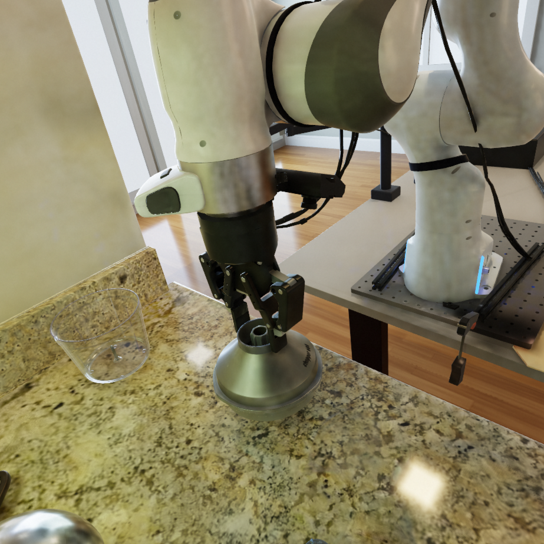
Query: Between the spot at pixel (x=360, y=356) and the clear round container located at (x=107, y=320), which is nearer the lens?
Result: the clear round container located at (x=107, y=320)
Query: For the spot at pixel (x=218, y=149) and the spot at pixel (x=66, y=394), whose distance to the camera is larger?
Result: the spot at pixel (x=66, y=394)
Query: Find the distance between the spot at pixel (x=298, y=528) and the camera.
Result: 41.7cm
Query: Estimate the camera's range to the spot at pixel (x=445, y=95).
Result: 61.1cm
